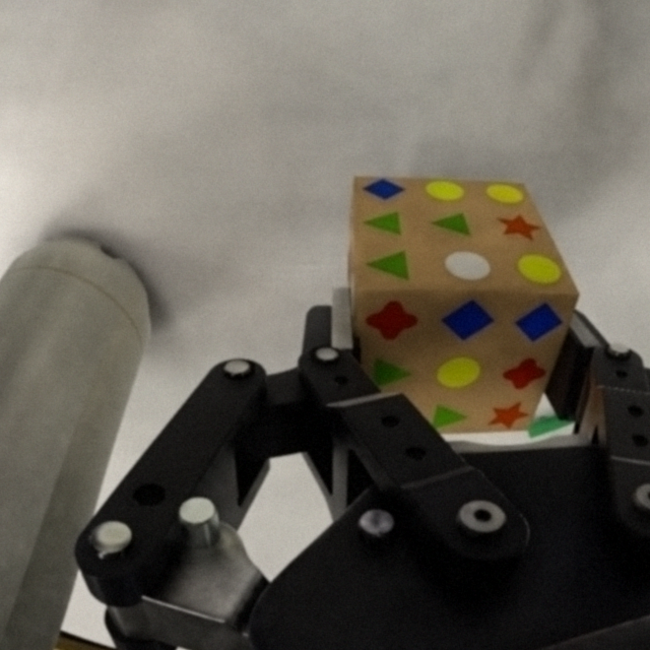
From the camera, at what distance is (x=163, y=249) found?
22.3cm

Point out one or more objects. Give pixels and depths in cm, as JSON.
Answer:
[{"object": "patterned cube", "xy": [432, 312], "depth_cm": 12.8}, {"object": "grey metal bottle", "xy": [11, 427], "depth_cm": 14.6}]

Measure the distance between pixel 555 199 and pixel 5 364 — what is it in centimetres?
20.4

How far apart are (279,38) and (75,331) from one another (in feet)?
0.390

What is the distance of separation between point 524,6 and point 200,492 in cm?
16.8

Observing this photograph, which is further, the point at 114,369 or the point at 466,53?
the point at 114,369

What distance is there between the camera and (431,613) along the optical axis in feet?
0.218

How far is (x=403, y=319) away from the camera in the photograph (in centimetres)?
12.9

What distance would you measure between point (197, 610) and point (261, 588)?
0.010m

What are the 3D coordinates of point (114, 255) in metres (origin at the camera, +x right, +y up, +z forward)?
(-0.088, 0.028, 0.226)

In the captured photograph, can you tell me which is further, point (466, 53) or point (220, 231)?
point (220, 231)

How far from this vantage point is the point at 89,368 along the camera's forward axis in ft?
0.588

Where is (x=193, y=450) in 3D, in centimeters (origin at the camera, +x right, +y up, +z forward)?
(-2.2, -2.2, 9.3)

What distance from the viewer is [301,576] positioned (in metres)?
0.072

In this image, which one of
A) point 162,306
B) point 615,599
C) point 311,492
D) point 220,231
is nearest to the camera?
point 615,599

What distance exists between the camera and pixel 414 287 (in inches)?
4.90

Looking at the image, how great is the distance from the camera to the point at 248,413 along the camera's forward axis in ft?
0.349

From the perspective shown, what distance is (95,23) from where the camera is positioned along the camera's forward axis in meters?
0.161
